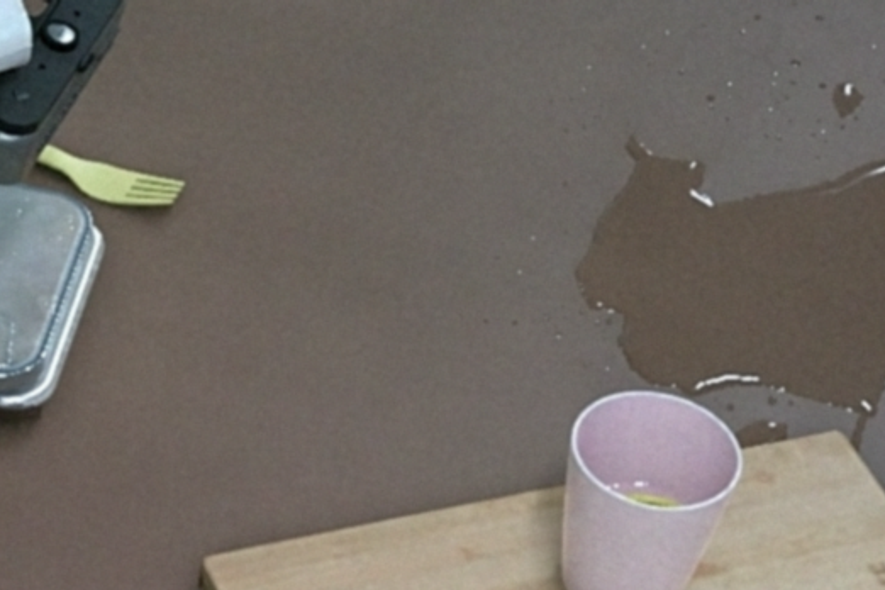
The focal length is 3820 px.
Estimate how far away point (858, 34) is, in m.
2.076
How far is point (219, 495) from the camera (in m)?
1.787
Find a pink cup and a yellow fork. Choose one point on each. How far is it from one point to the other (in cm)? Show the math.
Pink cup: at (643, 445), depth: about 172.6 cm
Yellow fork: at (117, 183), depth: about 193.2 cm
Offset in the image plane: about 27.3 cm
Depth offset = 193.2 - 172.6 = 20.6 cm
Distance = sqrt(offset in the image plane^2 + depth offset^2) = sqrt(27.3^2 + 20.6^2) = 34.2 cm
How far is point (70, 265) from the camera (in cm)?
183.6
